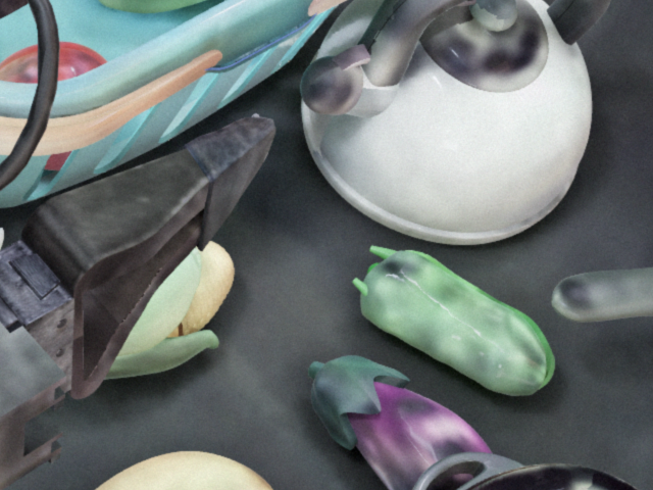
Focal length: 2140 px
How wide is the green cucumber, for grasping purposes? Measure in m.
0.033
Distance from the green cucumber at (409, 295) to the purple eggplant at (359, 411)? Measure in m.
0.058
Give the depth of the purple eggplant relative to the camera. Measure in m.
0.820
Guess the length of the green cucumber. Measure in m.
0.085
